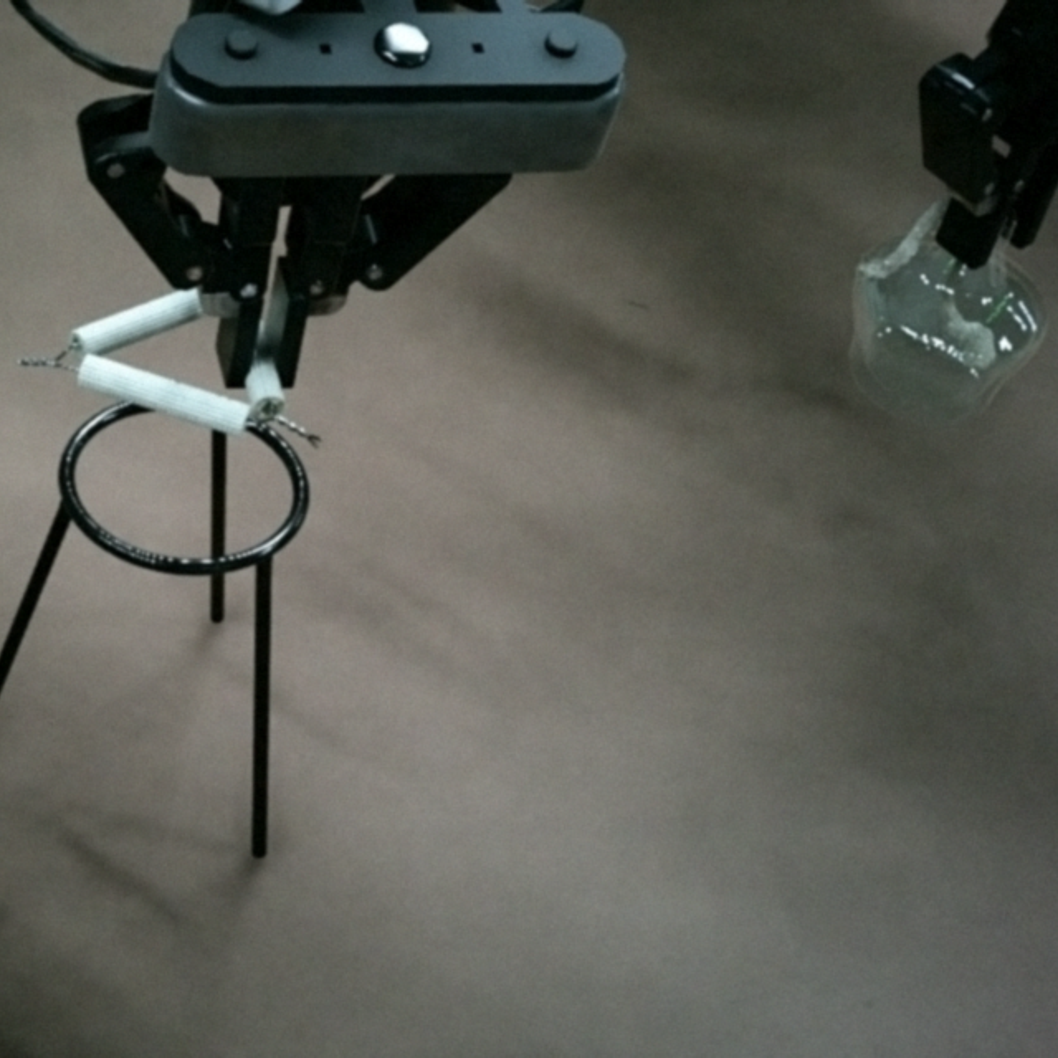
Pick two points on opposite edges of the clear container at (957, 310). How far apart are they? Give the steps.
Actual size ≈ 7.8 cm
Opposite edges: (853, 305), (1047, 315)
Apparent size = √((1047 - 853)² + (315 - 305)²) = 194 px
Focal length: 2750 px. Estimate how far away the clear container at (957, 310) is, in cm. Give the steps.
Depth = focal length × actual size / apparent size = 2750 × 7.8 / 194 = 110.6 cm
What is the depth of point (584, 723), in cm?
101.5
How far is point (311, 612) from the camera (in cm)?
103.6
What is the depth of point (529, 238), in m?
1.219
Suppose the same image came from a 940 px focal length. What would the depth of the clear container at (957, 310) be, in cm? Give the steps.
Depth = focal length × actual size / apparent size = 940 × 7.8 / 194 = 37.8 cm
